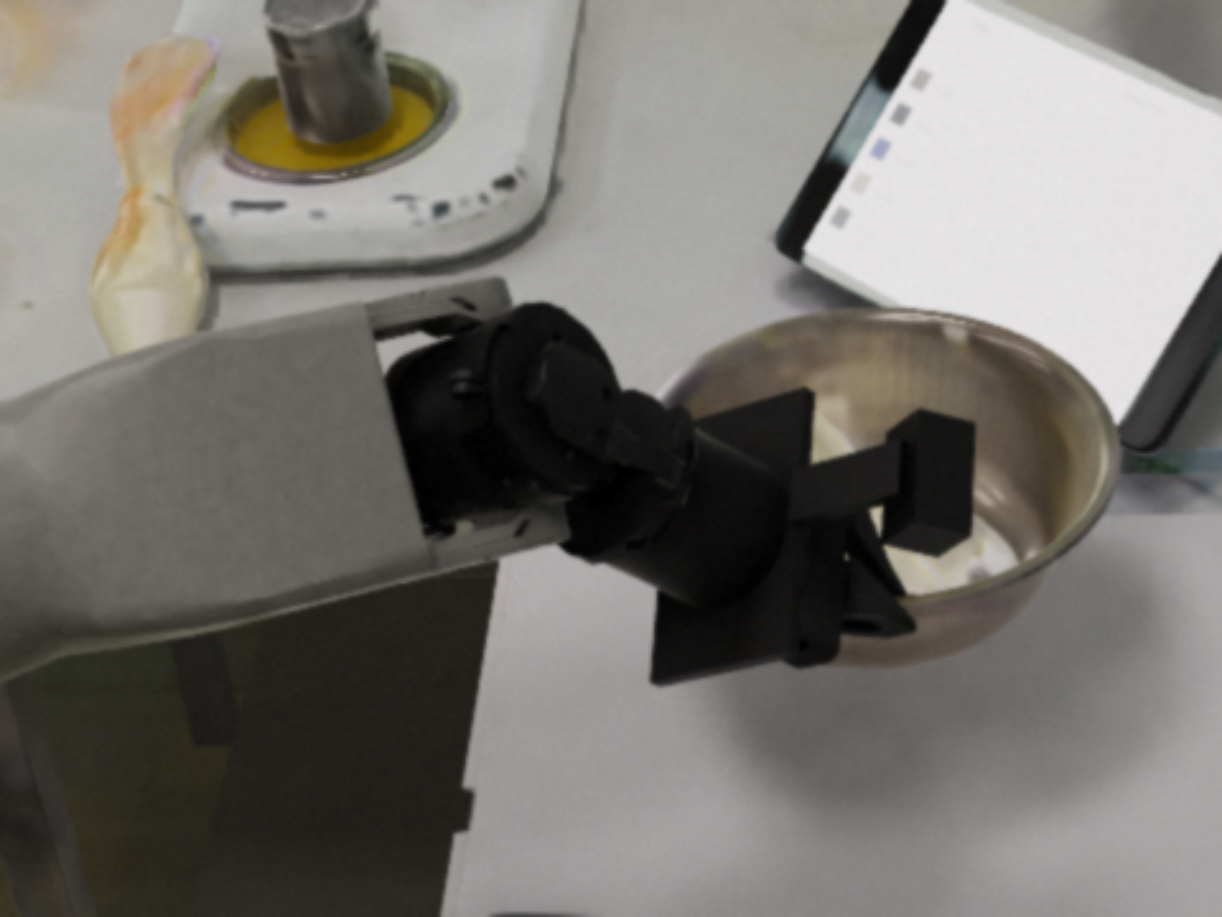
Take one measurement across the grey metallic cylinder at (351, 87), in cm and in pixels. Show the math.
True size ≈ 5.7 cm
Endpoints: (283, 99), (389, 81)
Size in the image = √((389 - 283)² + (99 - 81)²) = 108 px
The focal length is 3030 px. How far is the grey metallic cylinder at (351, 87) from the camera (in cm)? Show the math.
Depth = focal length × true size / size in the image = 3030 × 5.7 / 108 = 159.9 cm
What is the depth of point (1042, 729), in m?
1.249
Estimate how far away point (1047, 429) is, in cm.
125.0
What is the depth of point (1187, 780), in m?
1.215
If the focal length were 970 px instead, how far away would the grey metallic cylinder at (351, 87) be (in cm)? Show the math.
Depth = focal length × true size / size in the image = 970 × 5.7 / 108 = 51.2 cm
